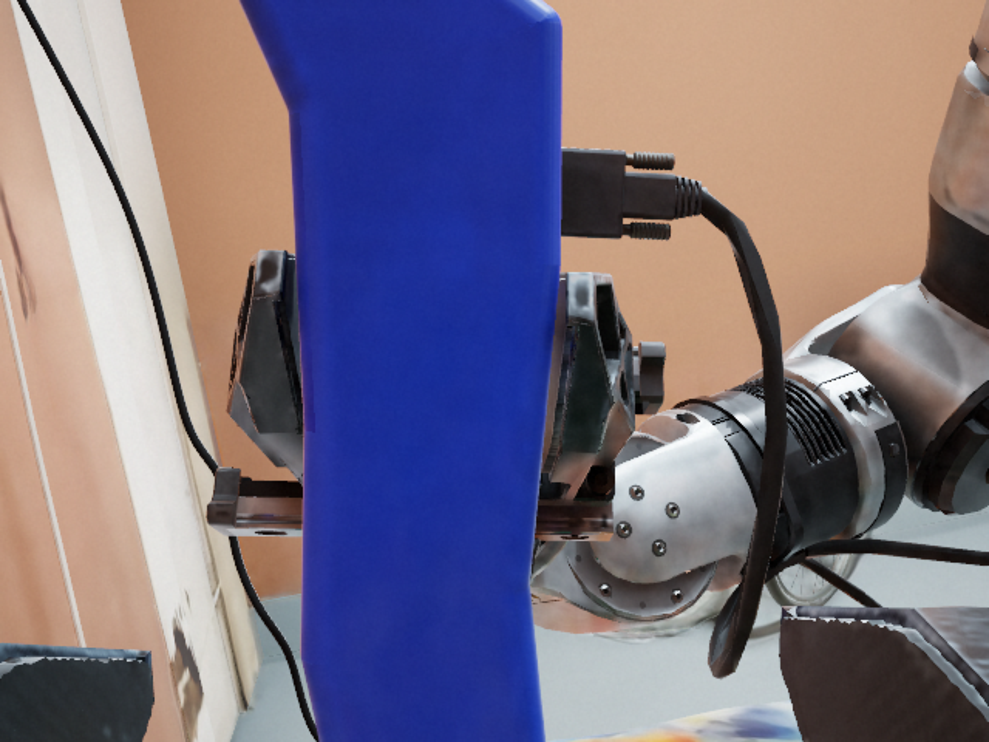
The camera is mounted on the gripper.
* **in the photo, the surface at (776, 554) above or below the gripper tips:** above
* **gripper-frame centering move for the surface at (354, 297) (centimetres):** left 1.5 and up 3.5
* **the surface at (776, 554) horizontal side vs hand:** right
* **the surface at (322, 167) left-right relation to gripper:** left
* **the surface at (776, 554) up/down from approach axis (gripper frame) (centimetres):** down 5.7
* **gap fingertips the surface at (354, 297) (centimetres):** 4.9
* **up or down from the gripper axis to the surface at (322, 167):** up
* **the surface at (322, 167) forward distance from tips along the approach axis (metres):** 0.032
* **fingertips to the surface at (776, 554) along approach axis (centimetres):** 21.4
